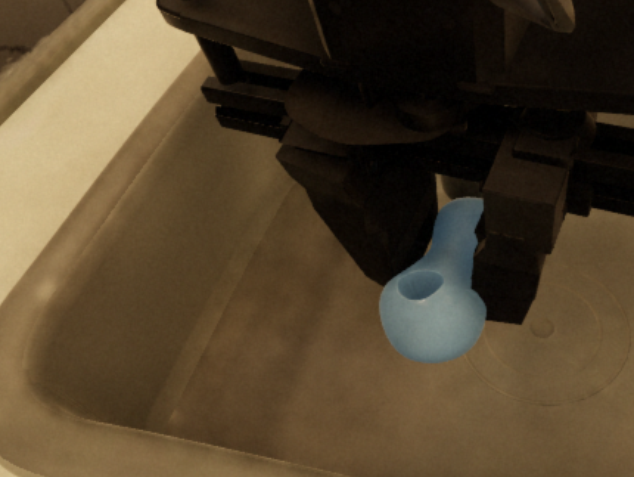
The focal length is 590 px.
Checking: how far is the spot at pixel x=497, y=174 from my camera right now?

about 0.091 m

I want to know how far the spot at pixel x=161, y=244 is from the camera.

about 0.181 m

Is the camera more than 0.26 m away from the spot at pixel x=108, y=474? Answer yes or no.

no

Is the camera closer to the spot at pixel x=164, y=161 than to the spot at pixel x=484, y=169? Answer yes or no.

no

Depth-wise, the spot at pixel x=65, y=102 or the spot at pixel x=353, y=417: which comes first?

the spot at pixel x=353, y=417

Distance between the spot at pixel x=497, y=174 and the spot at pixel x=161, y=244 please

about 0.115 m

